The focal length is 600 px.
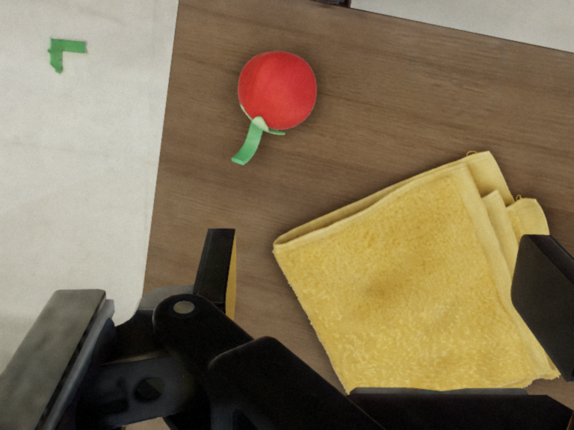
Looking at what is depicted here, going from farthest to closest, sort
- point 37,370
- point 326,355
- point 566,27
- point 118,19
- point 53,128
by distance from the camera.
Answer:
point 53,128 > point 118,19 > point 566,27 > point 326,355 > point 37,370

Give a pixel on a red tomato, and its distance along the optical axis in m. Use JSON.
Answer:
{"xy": [276, 97], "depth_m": 0.379}

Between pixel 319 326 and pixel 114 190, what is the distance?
0.87 metres

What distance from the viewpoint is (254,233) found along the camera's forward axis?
1.522 ft

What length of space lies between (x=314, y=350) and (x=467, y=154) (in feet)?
0.65

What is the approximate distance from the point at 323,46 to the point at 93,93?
0.87m

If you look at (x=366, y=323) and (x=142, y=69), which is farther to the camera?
(x=142, y=69)

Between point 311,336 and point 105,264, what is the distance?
90.1cm

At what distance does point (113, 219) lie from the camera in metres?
1.25

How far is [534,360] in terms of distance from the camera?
44.3 cm

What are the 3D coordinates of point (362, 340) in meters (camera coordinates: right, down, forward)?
(0.057, 0.095, 0.448)

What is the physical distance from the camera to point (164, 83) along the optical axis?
115.1 cm

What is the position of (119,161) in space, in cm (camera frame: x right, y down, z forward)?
(-34.1, -10.8, 121.1)

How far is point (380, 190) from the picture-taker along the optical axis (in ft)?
1.45

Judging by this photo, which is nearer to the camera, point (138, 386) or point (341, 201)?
point (138, 386)

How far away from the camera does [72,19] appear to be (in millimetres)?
1131

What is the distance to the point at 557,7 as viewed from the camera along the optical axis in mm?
1034

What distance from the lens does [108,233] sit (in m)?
1.26
